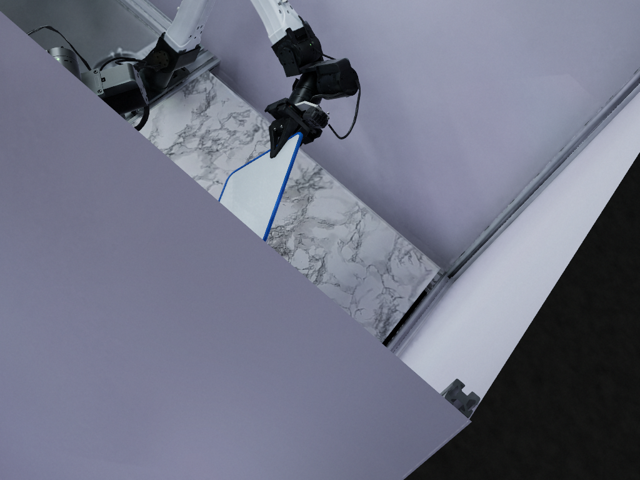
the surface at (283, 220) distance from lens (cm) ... 241
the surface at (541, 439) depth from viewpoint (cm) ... 345
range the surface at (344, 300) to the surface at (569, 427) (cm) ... 147
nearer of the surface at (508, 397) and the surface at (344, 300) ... surface at (344, 300)
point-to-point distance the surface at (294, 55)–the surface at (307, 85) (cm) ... 6
